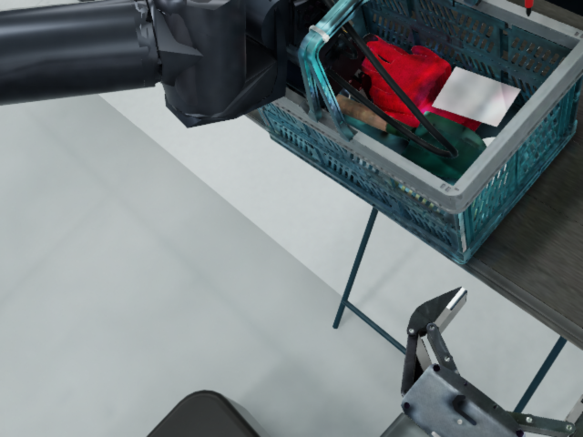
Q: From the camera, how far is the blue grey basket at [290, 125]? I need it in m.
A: around 0.731 metres
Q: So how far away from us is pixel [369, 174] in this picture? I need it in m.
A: around 0.670 metres
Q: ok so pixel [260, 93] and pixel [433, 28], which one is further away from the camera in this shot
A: pixel [433, 28]
